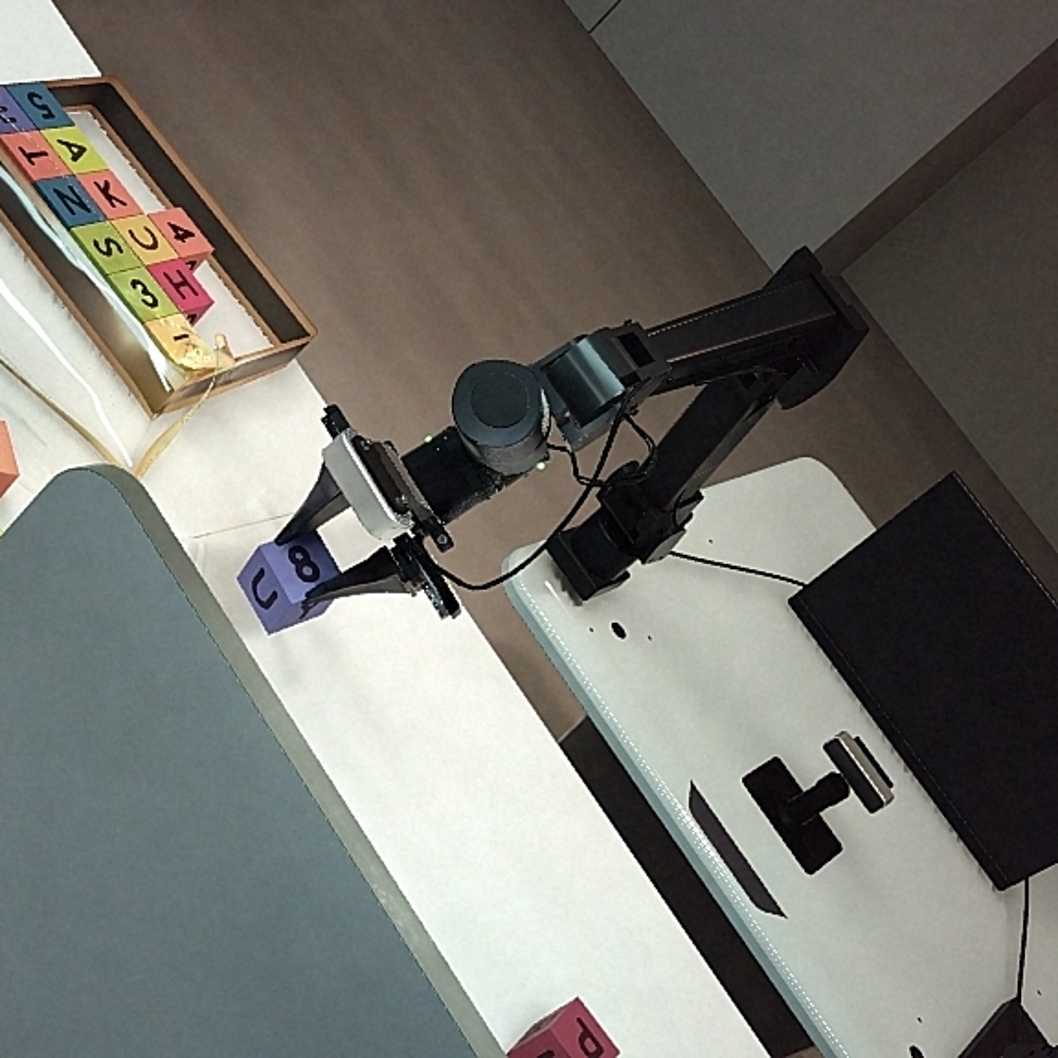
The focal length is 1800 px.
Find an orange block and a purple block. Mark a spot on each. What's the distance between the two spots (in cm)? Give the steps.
Orange block: pixel (180, 236), depth ≈ 156.1 cm
Purple block: pixel (267, 594), depth ≈ 127.2 cm
Gap across the image ≈ 31.2 cm
Depth gap = 156.1 − 127.2 = 28.9 cm
Straight-line distance = √(gap across the image² + depth gap²) = √(31.2² + 28.9²) = 42.5 cm
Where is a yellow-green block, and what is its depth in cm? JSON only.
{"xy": [72, 151], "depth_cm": 153.2}
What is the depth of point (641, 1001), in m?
1.423
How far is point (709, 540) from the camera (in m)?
1.975
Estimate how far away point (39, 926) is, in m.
0.914
